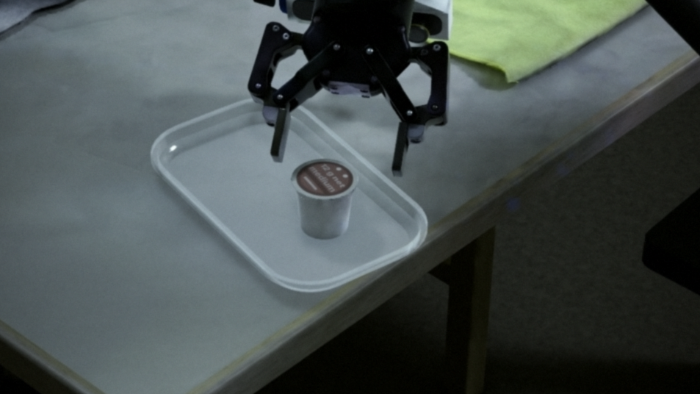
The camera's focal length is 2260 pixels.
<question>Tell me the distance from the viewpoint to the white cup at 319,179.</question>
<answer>1.70 m, roughly.</answer>
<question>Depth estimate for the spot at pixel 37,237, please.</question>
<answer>Its depth is about 1.71 m.</answer>
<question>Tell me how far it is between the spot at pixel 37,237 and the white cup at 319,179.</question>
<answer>About 0.22 m, straight-line.</answer>
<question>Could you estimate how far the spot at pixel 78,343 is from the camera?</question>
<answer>The camera is 1.62 m from the spot at pixel 78,343.</answer>
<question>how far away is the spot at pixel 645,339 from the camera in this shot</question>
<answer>Around 2.78 m.</answer>
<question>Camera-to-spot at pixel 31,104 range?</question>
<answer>About 1.85 m.</answer>
